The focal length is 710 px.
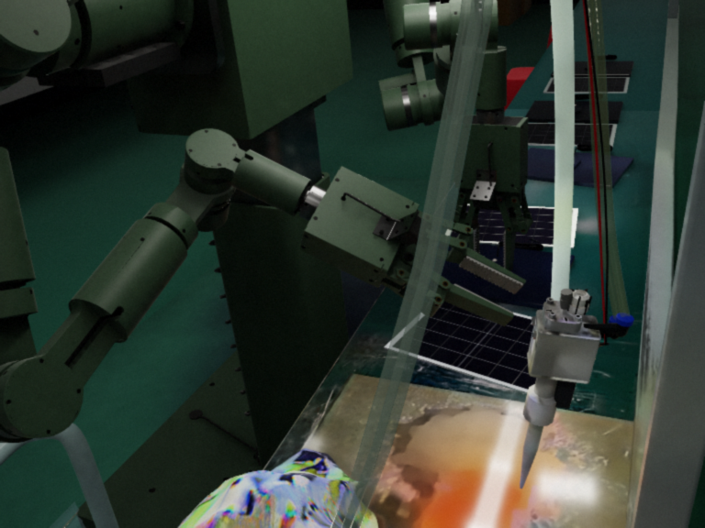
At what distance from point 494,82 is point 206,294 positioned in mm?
1852

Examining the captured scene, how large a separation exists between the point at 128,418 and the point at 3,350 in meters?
1.436

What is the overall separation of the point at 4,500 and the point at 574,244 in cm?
149.9

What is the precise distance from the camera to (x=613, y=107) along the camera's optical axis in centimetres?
168.5

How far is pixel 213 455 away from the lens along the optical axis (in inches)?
53.47

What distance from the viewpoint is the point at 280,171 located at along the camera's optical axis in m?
0.737

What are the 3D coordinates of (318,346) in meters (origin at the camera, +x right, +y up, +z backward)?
(-0.055, -0.132, -1.131)

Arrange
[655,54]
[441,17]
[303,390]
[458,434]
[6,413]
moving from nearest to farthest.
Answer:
[6,413] < [458,434] < [441,17] < [303,390] < [655,54]

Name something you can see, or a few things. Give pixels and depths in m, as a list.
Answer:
- grey metal fixture (565, 319): 0.538 m

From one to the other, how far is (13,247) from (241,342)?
0.555 meters

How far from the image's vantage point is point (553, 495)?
0.676 metres

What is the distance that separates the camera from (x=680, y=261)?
0.453 m

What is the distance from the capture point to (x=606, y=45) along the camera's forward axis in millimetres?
2290

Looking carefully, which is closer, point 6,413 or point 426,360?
point 6,413

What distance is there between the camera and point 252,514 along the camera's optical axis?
58.6cm

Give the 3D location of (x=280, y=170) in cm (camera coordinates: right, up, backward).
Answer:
(-7.5, 9.6, -73.7)

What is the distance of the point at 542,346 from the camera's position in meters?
0.550

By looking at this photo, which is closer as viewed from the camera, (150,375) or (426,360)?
(426,360)
